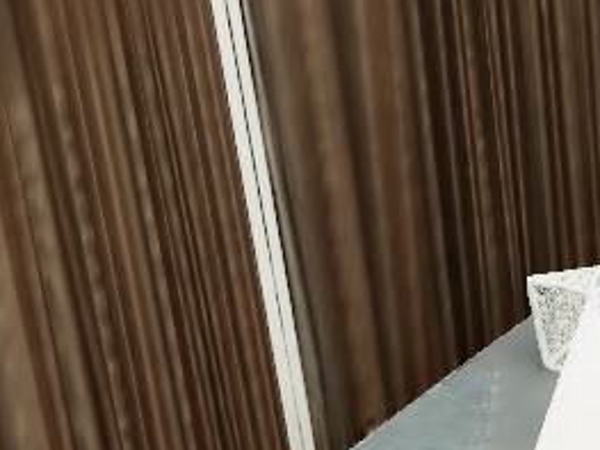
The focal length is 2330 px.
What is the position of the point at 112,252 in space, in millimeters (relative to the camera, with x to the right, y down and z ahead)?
(-122, 18, 1523)

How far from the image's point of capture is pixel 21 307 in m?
1.436

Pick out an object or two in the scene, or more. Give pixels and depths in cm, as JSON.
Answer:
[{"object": "long white bar", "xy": [594, 446], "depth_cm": 158.3}]

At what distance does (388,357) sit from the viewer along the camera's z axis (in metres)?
1.864

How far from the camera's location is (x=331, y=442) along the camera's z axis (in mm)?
1867

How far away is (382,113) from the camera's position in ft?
5.826

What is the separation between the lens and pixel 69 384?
1.494m

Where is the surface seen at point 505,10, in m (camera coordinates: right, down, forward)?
(0.162, -0.169, 1.831)

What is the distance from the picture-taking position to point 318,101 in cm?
174.2

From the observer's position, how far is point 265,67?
171.3cm

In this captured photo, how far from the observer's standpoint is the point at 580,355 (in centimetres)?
163.9
